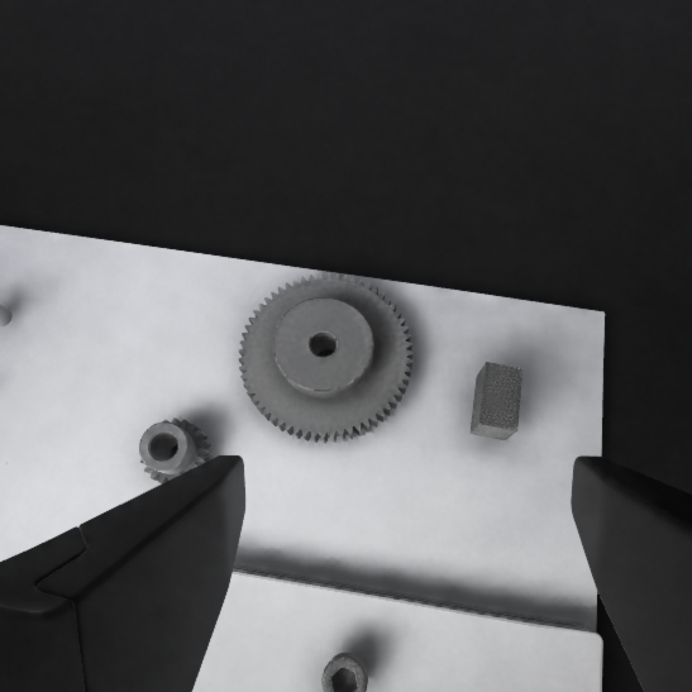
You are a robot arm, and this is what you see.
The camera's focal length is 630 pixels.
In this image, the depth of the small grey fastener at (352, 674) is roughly 0.186 m.
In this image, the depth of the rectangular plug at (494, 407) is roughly 0.204 m.
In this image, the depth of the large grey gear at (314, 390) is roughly 0.215 m.
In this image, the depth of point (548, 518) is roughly 0.219 m.
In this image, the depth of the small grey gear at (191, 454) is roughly 0.216 m.
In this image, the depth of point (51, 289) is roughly 0.253 m.
